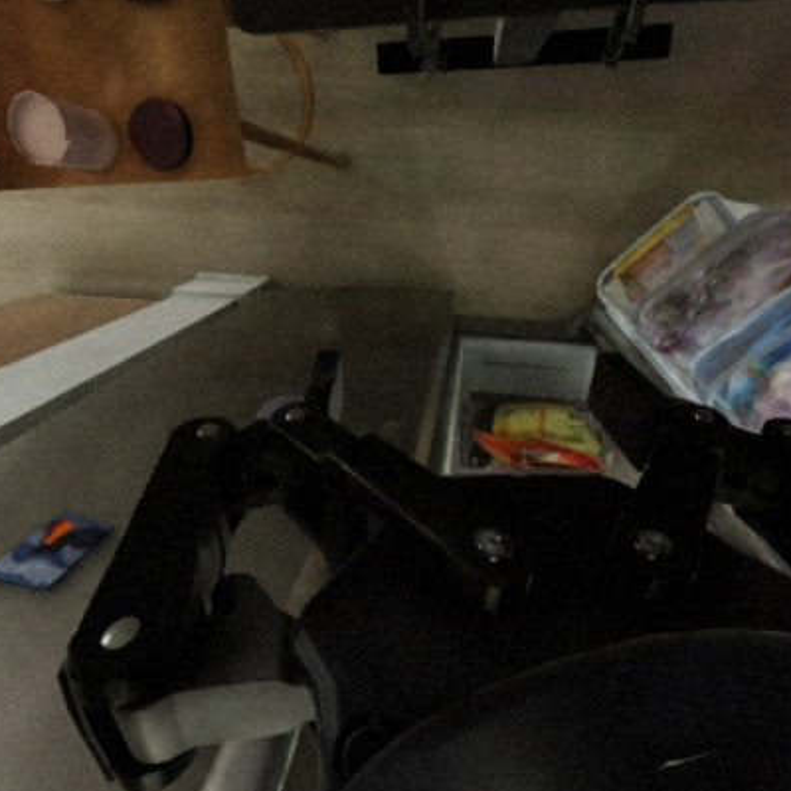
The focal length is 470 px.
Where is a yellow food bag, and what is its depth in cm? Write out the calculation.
Position in the image: (515, 422)
Edges: (494, 415), (595, 433)
Size in pixels = √((595 − 494)² + (433 − 415)²) = 103 px
Real size ≈ 19.7 cm
Depth = focal length × real size / size in pixels = 470 × 19.7 / 103 = 89.9 cm
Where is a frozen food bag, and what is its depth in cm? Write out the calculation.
Position in the image: (532, 449)
Edges: (478, 443), (601, 462)
Size in pixels = √((601 − 478)² + (462 − 443)²) = 124 px
Real size ≈ 23.1 cm
Depth = focal length × real size / size in pixels = 470 × 23.1 / 124 = 87.6 cm
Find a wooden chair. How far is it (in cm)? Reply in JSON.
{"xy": [95, 58], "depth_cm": 67.2}
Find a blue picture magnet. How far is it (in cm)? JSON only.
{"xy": [70, 546], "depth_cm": 39.4}
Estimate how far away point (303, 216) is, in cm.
130.2
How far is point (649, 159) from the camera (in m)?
1.109
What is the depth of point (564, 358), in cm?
118.7
